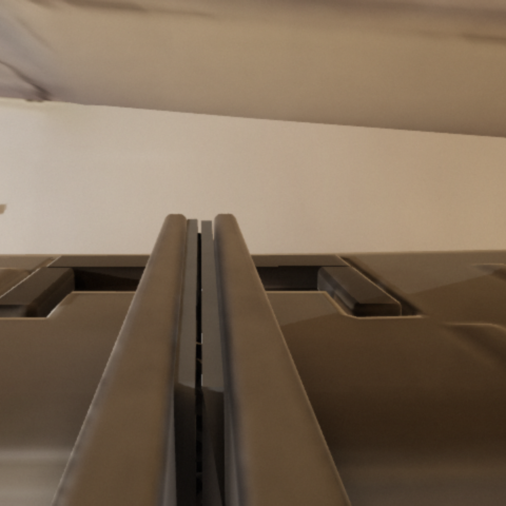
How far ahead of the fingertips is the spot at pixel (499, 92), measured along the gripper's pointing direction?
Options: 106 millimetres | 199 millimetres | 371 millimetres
199 millimetres

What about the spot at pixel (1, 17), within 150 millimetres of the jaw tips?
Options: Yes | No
No

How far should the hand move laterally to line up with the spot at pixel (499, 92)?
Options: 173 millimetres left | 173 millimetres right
173 millimetres right

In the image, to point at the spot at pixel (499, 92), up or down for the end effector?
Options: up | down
up

